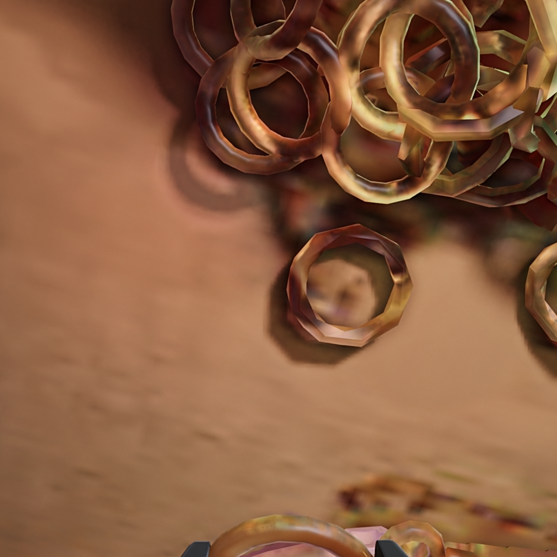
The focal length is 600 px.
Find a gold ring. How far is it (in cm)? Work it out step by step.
Position in the image: (309, 532)
Edge pixels: (218, 535), (352, 535)
Size in the image = 352 − 218 = 134 px
Actual size ≈ 2.1 cm
Distance = focal length × actual size ÷ size in the image = 600 × 2.1 ÷ 134 = 9.4 cm
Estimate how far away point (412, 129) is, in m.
0.11
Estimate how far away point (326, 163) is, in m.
0.12
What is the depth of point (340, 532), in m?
0.09
